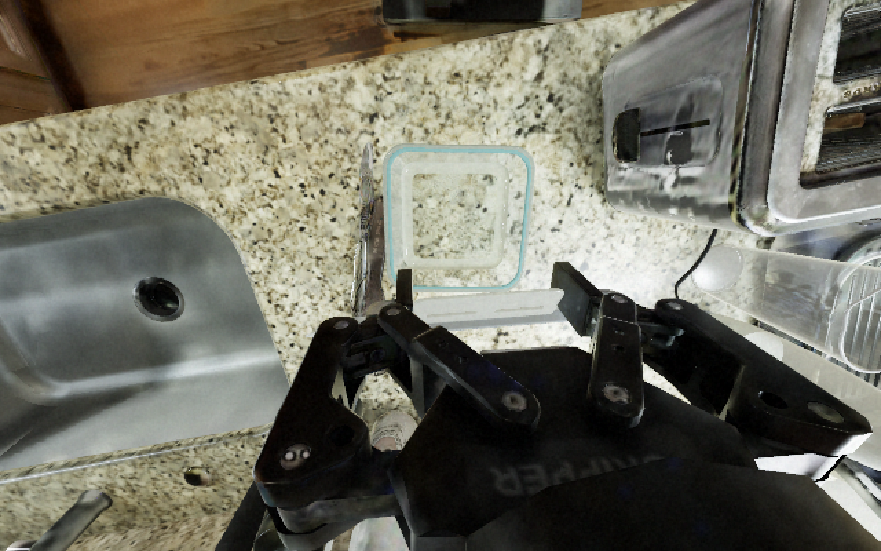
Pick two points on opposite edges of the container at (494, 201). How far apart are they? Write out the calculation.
Physical span ≈ 16.3 cm
Edge pixels: (459, 144), (459, 291)
Apparent span = 291 − 144 = 147 px
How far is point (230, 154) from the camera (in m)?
0.366
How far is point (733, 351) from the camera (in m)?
0.093
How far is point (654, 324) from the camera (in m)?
0.115
